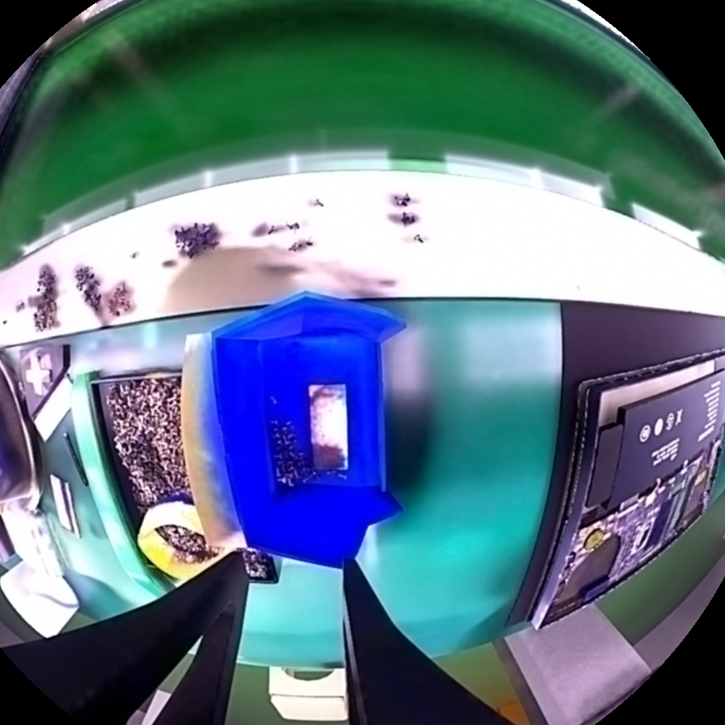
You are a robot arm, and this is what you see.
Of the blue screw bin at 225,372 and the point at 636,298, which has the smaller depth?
blue screw bin at 225,372
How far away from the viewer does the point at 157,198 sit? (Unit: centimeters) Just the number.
15.8
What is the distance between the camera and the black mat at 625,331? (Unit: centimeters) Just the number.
17.5
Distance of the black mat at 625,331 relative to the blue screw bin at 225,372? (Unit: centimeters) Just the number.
27.1
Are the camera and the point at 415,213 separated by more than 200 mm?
No.
